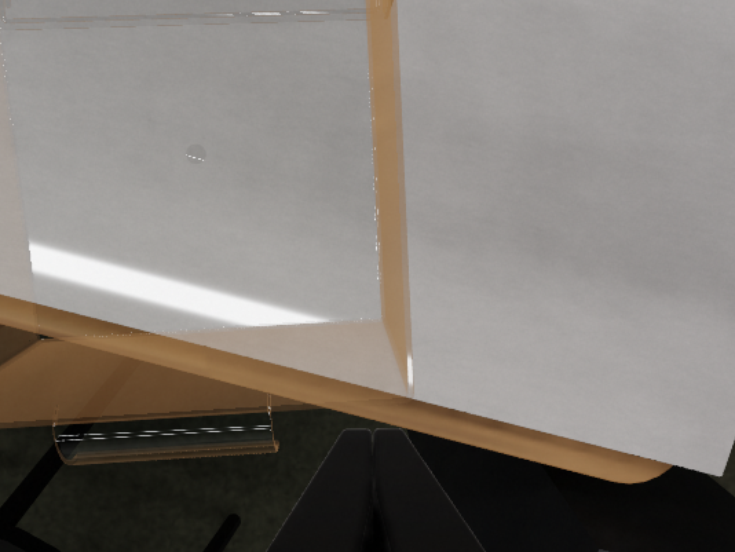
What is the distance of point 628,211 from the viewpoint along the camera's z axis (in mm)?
314

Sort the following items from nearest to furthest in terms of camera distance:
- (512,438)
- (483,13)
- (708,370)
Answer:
(483,13)
(708,370)
(512,438)

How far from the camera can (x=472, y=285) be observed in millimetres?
316

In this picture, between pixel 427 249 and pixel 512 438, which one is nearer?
pixel 427 249

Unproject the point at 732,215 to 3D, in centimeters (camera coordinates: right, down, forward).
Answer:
(15.3, -2.5, 31.6)

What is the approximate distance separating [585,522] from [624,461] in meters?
0.038

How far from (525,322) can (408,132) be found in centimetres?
9.4

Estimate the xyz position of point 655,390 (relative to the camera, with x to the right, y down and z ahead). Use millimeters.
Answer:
(125, 49, 325)

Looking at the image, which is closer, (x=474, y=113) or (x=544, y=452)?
(x=474, y=113)

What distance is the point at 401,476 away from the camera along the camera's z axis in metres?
0.093

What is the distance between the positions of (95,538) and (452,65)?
96.4cm

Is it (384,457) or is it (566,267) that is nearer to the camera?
(384,457)

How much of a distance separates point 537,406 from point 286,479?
2.554 ft

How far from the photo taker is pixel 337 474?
0.093m

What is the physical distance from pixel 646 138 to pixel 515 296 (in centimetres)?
8.4

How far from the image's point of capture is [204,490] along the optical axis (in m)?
1.043

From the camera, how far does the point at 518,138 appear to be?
0.308 meters

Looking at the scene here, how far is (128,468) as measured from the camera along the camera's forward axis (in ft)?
3.396

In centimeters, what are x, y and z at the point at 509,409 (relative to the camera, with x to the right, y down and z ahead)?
(6.1, 5.8, 32.4)

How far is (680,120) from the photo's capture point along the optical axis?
310 millimetres

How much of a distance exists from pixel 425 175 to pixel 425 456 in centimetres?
49.2

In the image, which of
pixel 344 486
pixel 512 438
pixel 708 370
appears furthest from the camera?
pixel 512 438

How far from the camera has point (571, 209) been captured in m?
0.313
